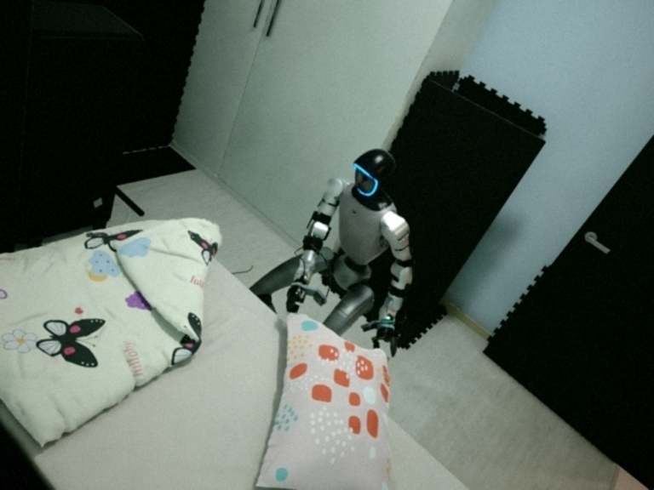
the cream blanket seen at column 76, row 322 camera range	1.55 m
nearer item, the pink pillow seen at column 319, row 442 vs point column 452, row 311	the pink pillow seen at column 319, row 442
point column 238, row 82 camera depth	3.06 m
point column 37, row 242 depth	2.37 m
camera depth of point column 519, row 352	2.89 m
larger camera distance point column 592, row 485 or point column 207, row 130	point column 207, row 130
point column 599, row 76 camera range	2.47 m
